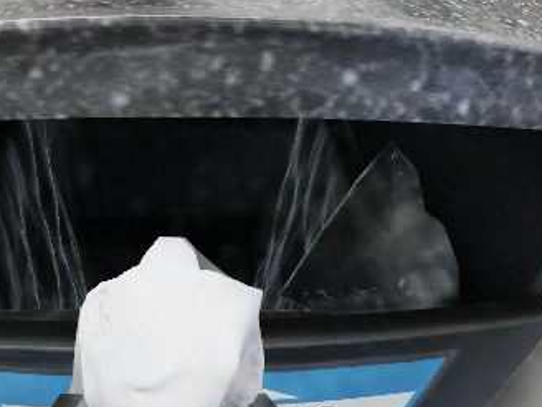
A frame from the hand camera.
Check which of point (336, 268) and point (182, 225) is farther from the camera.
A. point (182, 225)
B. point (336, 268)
A. point (182, 225)
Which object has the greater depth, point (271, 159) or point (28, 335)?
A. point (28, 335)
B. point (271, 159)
B. point (271, 159)
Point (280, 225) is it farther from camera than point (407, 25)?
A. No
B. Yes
B. Yes
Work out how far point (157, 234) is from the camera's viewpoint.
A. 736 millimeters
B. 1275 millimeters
A. 736 millimeters
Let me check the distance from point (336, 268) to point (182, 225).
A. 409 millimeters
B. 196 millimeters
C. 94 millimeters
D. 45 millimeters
A. 409 millimeters
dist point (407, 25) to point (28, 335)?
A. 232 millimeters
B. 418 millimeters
A. 232 millimeters
